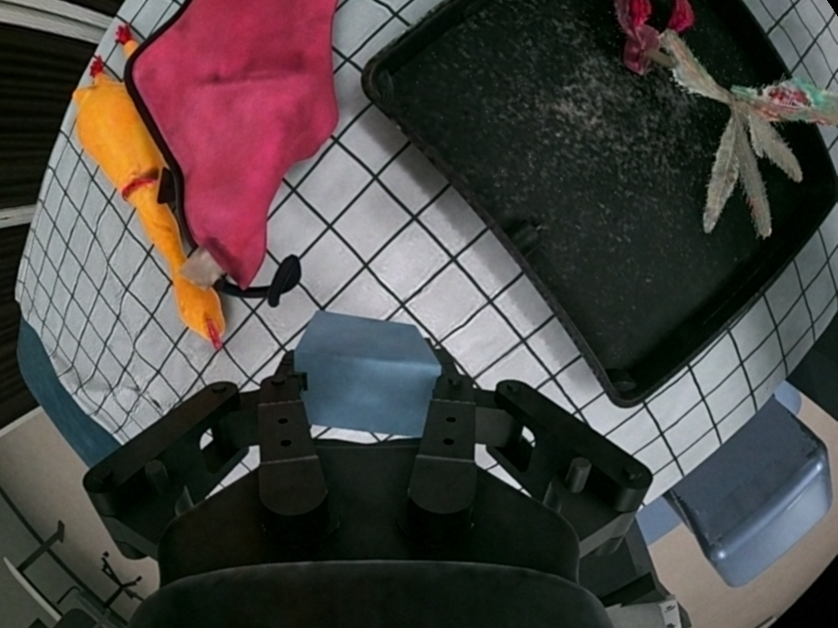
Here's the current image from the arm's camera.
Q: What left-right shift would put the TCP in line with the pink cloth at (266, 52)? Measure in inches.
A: 2.7 inches left
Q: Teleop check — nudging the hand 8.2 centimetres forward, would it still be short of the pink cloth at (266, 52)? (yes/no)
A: Yes
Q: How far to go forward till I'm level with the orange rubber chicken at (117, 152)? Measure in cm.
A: 12.3 centimetres
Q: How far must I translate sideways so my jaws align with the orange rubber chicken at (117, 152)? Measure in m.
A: 0.197 metres left
